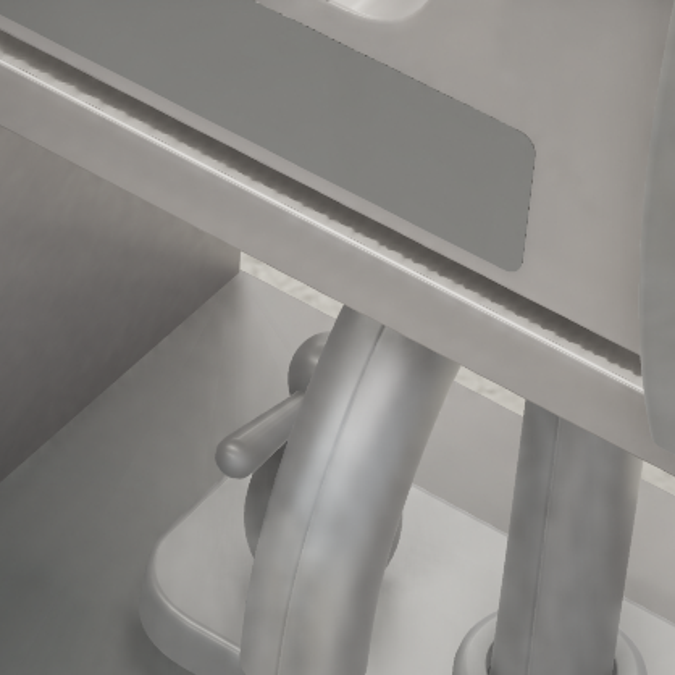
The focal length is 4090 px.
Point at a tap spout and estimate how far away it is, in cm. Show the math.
Location: (310, 609)
Edge pixels: (272, 489), (396, 528)
Apparent size = √((396 - 272)² + (528 - 489)²) = 130 px
Physical size ≈ 1.9 cm
Distance from the camera = focal length × physical size / apparent size = 4090 × 1.9 / 130 = 59.8 cm
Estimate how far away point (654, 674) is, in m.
0.745
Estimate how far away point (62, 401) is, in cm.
79.3
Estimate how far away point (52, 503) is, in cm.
78.4
